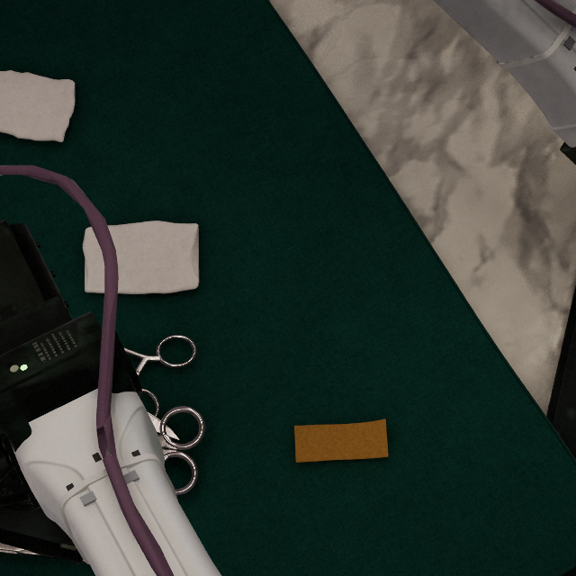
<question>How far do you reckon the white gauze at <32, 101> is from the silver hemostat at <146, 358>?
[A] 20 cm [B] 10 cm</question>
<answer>[A]</answer>
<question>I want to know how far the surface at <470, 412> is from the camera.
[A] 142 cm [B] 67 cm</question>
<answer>[A]</answer>
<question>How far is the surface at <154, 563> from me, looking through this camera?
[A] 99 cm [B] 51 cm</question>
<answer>[A]</answer>
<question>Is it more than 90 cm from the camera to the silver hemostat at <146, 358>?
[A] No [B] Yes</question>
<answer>[B]</answer>
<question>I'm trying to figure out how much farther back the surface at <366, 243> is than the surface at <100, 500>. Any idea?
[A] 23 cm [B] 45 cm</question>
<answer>[B]</answer>
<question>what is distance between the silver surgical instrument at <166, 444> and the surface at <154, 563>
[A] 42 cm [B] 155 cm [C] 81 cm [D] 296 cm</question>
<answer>[A]</answer>
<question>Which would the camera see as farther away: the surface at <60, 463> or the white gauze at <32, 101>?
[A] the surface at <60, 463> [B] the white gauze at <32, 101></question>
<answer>[B]</answer>
